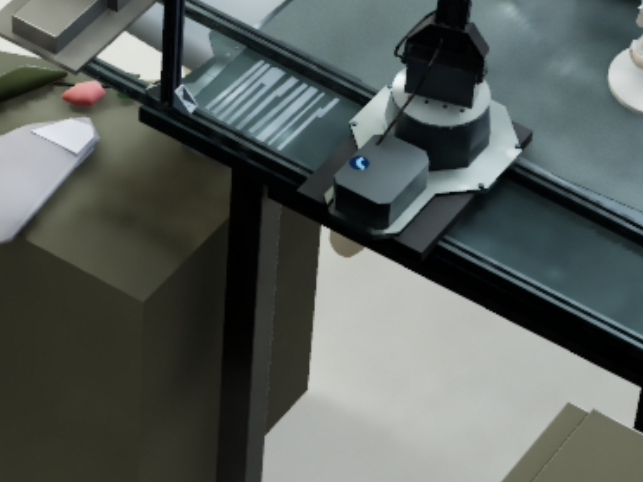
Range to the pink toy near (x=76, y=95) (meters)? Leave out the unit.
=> 4.40
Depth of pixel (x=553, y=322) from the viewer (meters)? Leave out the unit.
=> 3.94
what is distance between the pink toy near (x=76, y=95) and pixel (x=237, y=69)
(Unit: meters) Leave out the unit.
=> 0.30
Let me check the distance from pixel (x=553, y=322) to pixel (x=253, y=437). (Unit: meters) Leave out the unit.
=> 0.71
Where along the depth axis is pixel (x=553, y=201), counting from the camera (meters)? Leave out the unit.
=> 4.07
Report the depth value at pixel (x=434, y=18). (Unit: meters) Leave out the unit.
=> 3.97
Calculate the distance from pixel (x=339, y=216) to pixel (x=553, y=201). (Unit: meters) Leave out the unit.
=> 0.29
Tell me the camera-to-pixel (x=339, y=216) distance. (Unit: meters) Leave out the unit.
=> 3.97
